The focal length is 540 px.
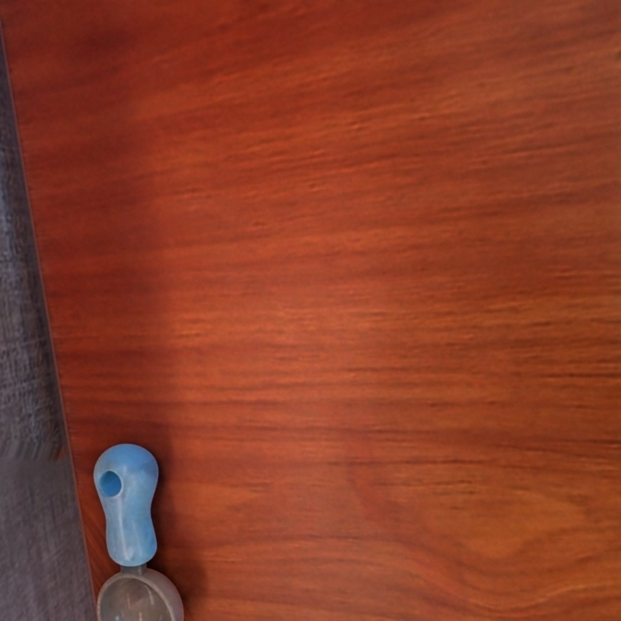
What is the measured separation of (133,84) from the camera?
19.0cm

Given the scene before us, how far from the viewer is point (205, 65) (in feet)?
0.596

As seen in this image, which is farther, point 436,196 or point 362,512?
point 362,512

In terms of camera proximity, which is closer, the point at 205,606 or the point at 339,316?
the point at 339,316

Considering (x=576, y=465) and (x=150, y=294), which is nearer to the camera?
(x=576, y=465)

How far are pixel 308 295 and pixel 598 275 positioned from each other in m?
0.089

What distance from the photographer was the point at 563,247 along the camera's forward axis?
0.527 ft

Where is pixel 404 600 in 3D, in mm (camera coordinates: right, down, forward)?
(33, 103, 193)

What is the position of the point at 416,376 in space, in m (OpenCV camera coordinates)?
(0.035, 0.022, 0.179)

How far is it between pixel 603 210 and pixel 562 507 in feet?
0.306

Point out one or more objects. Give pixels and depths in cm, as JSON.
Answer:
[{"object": "scoop", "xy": [127, 499], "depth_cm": 19.6}]

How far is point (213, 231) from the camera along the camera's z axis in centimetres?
19.0

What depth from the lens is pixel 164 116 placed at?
189mm

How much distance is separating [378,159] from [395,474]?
0.105 metres

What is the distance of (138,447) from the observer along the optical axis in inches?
8.03

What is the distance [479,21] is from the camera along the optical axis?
157mm

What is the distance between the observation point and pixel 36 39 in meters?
0.197

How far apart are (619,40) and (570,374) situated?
95 mm
